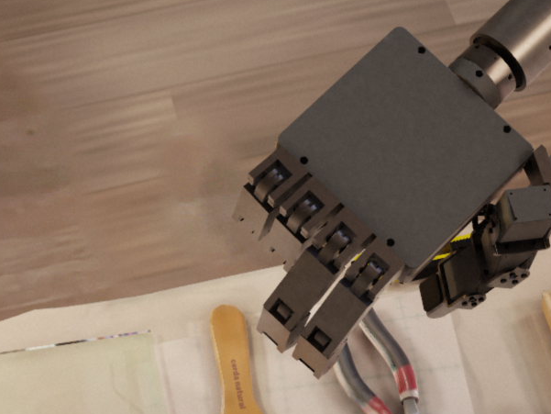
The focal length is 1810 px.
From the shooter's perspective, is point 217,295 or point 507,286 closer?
point 507,286

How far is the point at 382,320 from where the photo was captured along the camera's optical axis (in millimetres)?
1374

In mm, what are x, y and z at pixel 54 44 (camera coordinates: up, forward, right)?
(263, 2933, -358)

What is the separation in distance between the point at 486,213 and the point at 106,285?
1.457 meters

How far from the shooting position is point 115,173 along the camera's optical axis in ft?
8.964

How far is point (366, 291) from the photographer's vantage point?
115.0 centimetres

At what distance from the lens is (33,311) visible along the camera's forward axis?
1408 millimetres

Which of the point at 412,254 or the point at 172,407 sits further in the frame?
the point at 172,407

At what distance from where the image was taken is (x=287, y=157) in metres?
1.154

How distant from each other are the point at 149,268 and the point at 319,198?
1475 millimetres

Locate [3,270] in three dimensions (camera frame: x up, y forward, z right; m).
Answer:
(-0.092, 2.623, -0.395)

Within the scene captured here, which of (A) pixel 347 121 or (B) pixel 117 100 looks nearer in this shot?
(A) pixel 347 121

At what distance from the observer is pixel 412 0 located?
293.7 centimetres

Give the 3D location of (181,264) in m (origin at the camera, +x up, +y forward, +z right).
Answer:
(-0.083, 2.604, -0.136)

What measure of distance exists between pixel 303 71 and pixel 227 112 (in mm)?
143

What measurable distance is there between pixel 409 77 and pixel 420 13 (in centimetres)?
175.3

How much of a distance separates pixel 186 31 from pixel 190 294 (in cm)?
156.4

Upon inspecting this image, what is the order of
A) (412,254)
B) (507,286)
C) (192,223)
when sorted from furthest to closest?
(192,223)
(507,286)
(412,254)

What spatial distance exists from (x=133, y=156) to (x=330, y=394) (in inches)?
57.46

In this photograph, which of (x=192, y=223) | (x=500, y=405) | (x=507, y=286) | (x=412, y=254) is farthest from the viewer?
(x=192, y=223)

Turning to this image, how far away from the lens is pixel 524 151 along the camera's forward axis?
1.174 m

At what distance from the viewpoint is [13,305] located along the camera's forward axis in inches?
101.49

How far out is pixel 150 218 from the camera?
2.668 meters
